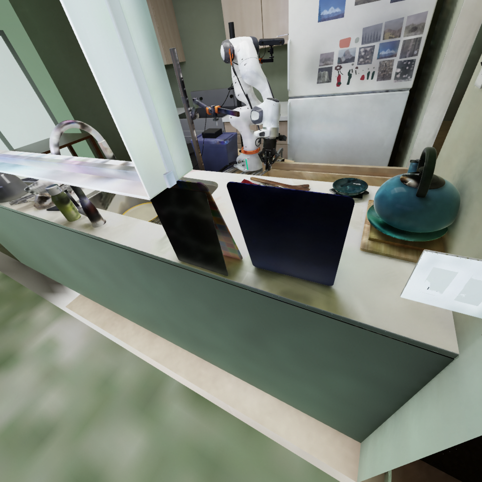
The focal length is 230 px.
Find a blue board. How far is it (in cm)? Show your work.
Pixel: (305, 239)
Endpoints: (236, 215), (344, 242)
Apparent size = √((344 - 236)² + (242 - 215)²) = 111 px
True size ≈ 22.9 cm
Distance from the camera = focal length × true size / apparent size = 230 × 22.9 / 111 = 47.5 cm
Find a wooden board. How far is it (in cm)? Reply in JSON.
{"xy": [415, 257], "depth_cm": 61.2}
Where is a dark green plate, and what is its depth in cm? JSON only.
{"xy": [354, 183], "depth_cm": 93.2}
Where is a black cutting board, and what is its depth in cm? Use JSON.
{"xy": [186, 228], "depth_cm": 60.1}
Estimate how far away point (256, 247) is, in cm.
58.4
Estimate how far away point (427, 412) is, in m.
0.503
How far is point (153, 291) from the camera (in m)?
1.030
